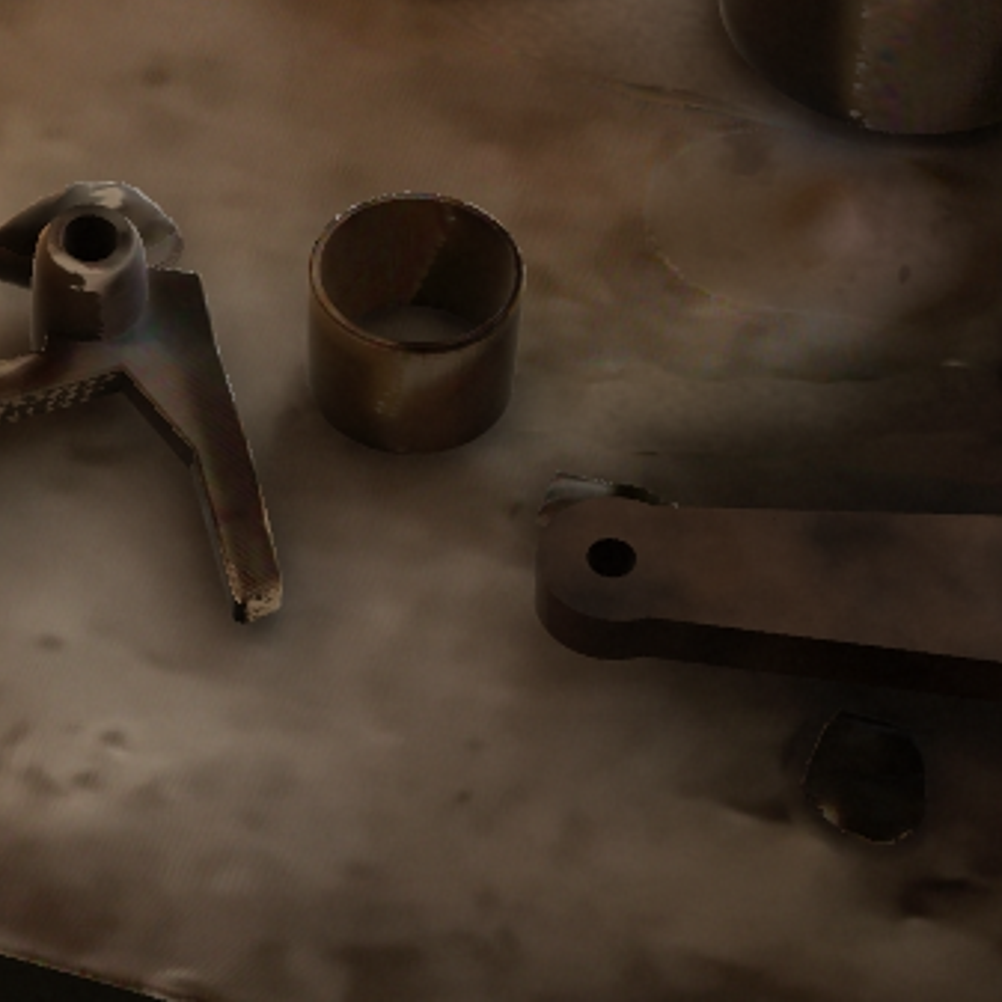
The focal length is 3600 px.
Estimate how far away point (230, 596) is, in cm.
96.7
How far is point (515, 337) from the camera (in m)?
0.99
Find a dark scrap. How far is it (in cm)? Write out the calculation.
Pixel: (872, 759)
Opposite edges: (809, 758), (927, 797)
Span in pixels = √((927 - 809)² + (797 - 758)²) = 124 px
Actual span ≈ 3.2 cm
Depth = focal length × actual span / span in pixels = 3600 × 3.2 / 124 = 92.9 cm
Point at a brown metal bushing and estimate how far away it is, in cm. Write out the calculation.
Pixel: (468, 393)
Opposite edges: (416, 193), (416, 454)
Span in pixels = 454 - 193 = 261 px
Actual span ≈ 7.3 cm
Depth = focal length × actual span / span in pixels = 3600 × 7.3 / 261 = 100.7 cm
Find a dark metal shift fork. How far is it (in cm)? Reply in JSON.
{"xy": [99, 301], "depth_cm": 98.9}
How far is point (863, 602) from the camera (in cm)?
92.6
